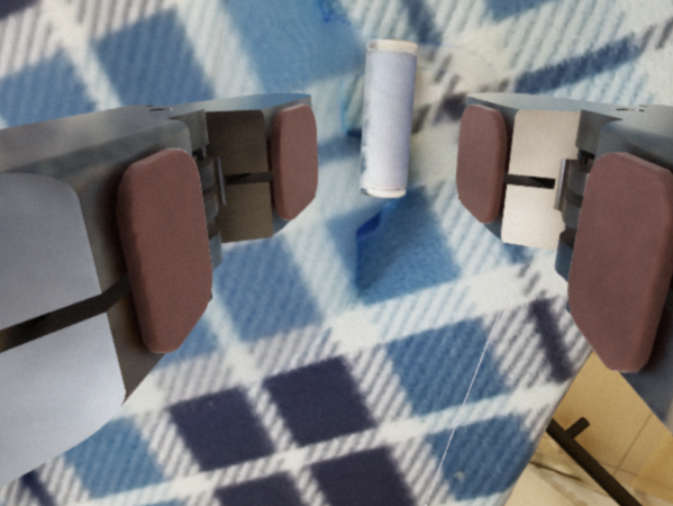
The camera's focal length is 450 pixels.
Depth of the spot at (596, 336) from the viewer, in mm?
68 millimeters
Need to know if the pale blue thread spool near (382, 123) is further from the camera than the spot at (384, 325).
no
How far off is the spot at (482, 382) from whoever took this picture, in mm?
232 millimeters
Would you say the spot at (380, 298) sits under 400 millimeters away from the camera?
yes
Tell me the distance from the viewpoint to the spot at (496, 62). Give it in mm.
187 millimeters
